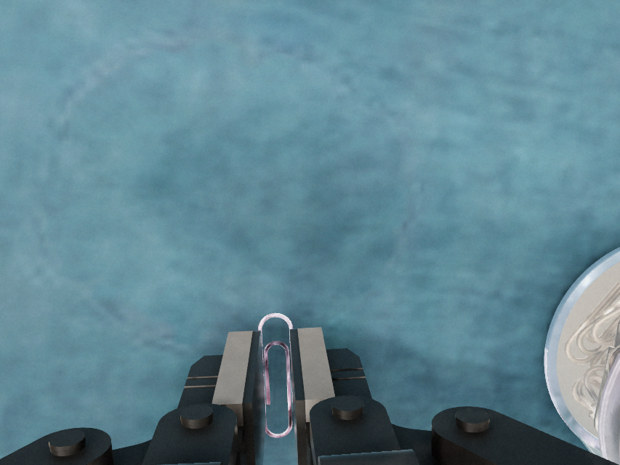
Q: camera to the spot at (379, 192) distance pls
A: 166 millimeters
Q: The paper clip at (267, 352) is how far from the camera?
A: 160 millimeters
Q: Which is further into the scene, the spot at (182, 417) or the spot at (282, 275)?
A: the spot at (282, 275)
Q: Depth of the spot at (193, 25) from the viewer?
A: 156 millimeters
